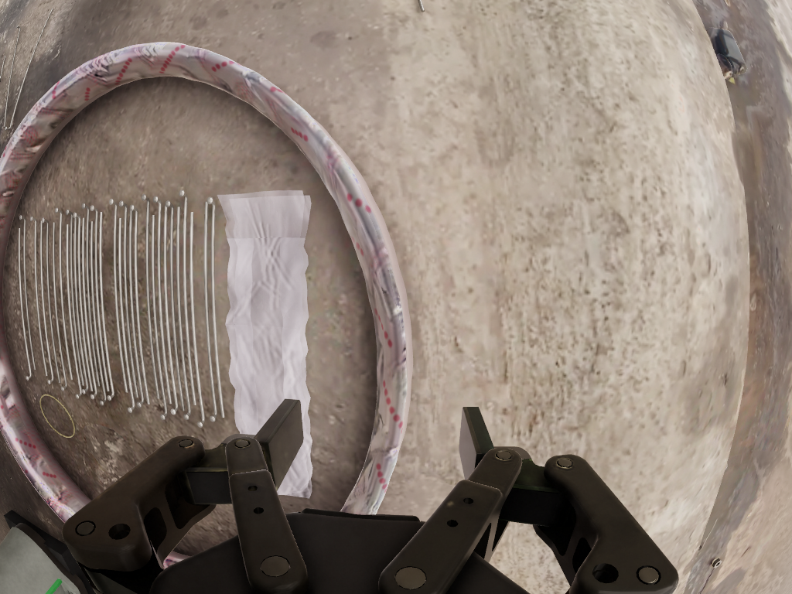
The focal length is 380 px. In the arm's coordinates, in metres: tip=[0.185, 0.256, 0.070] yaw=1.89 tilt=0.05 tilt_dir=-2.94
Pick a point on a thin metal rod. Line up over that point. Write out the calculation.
Thin metal rod: pixel (165, 293)
Going straight down, the gripper lands at: (388, 382)
Error right in the image ≈ -0.169 m
Error up in the image ≈ 0.043 m
Image right, in the arm's axes = (cos(yaw), sin(yaw)) = (cos(1.89), sin(1.89)) = (-0.314, 0.949)
Image up, in the arm's axes = (-sin(yaw), cos(yaw)) = (-0.949, -0.314)
Move = error right * image right + error up * image up = -0.169 * (-0.314, 0.949) + 0.043 * (-0.949, -0.314) = (0.012, -0.174) m
Goal = tip + move = (0.185, 0.256) + (0.012, -0.174) = (0.197, 0.082) m
Length of the move = sqrt(0.012^2 + (-0.174)^2) = 0.174 m
Already lined up (within 0.02 m)? 0.174 >= 0.02, so no
